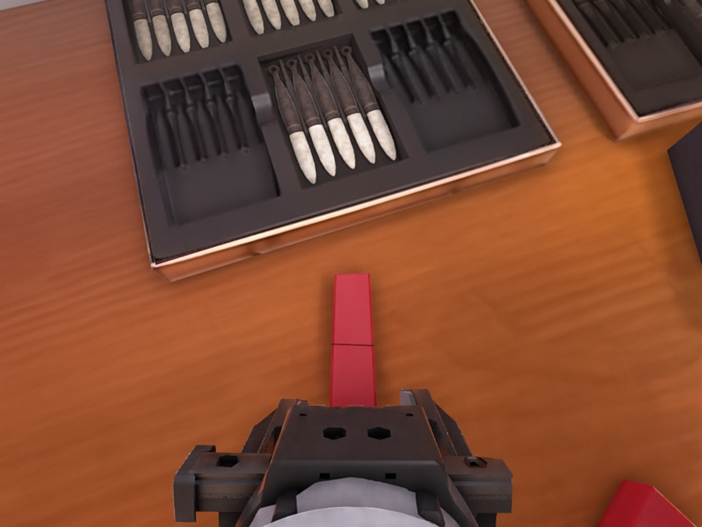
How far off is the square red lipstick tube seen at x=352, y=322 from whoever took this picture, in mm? 192
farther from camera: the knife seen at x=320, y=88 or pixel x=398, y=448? knife seen at x=320, y=88
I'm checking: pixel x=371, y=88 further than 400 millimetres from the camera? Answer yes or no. No
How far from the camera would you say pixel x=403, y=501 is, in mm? 77
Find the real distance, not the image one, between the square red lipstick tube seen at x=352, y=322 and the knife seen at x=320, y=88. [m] 0.143
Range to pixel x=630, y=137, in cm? 24.9
